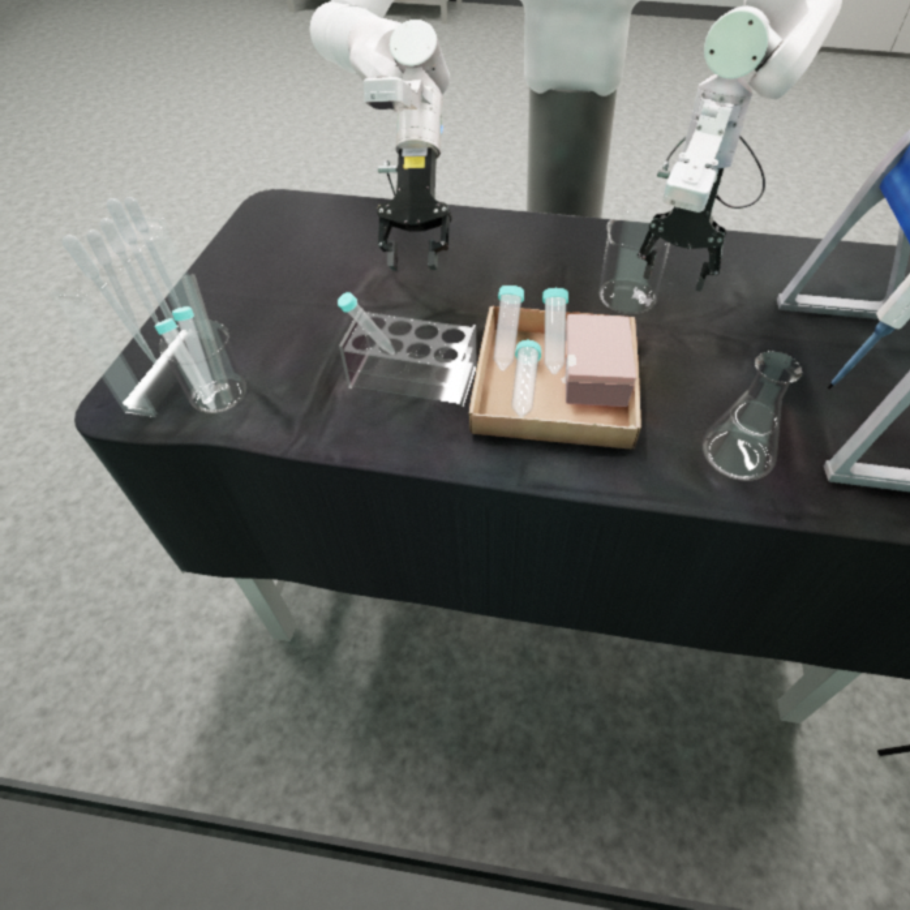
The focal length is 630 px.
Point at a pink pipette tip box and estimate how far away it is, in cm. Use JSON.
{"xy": [606, 361], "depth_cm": 78.7}
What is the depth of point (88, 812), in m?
1.141
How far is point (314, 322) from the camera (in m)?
0.917
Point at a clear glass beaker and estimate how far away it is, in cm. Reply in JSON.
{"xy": [204, 391], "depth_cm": 76.0}
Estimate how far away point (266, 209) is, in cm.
111.8
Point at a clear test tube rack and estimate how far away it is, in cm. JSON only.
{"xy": [421, 372], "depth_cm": 84.1}
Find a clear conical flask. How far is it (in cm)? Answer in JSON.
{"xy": [743, 429], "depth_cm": 69.6}
